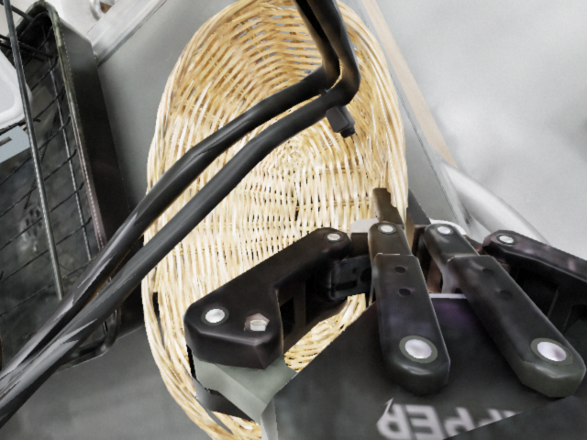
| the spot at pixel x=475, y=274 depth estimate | 9 cm |
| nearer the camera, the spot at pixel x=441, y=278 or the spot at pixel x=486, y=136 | The spot at pixel x=441, y=278 |
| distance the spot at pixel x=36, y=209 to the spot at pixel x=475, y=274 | 41 cm |
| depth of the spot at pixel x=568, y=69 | 88 cm |
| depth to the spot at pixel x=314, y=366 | 8 cm |
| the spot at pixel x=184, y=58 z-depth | 22 cm |
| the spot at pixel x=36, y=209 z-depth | 37 cm |
